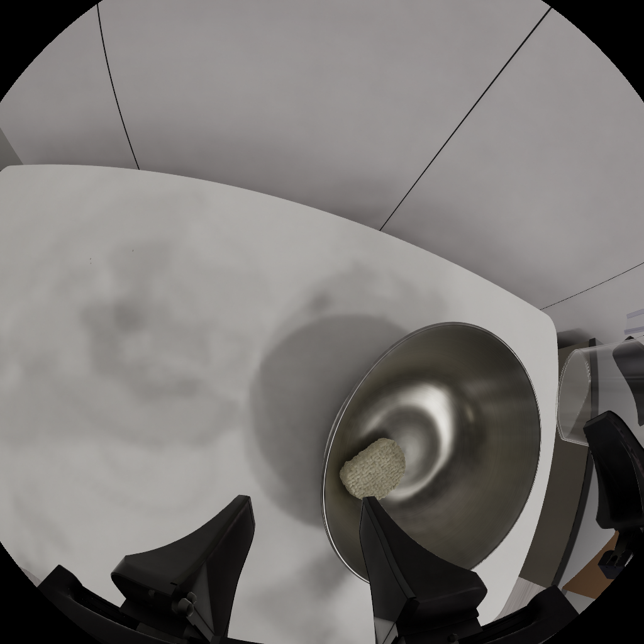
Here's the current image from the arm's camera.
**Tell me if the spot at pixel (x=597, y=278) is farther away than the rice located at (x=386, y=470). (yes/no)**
Yes

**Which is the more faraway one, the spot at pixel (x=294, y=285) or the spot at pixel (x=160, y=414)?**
The spot at pixel (x=294, y=285)

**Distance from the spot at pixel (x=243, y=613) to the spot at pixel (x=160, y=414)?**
238mm

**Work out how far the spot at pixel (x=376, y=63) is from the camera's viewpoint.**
150mm

